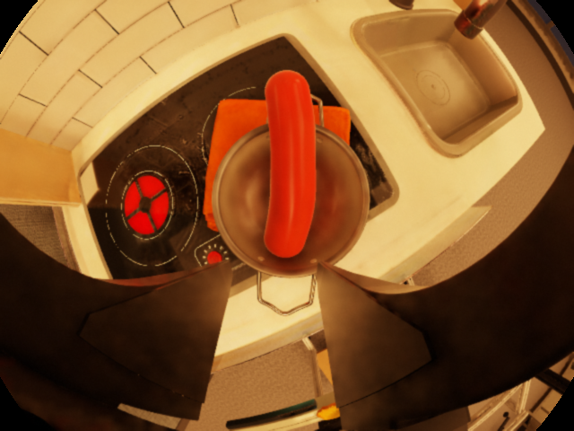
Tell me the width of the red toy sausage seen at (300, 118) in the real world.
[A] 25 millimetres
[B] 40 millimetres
[A] 25 millimetres
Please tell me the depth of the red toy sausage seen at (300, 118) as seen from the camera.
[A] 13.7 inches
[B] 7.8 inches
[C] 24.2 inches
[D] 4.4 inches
[D] 4.4 inches
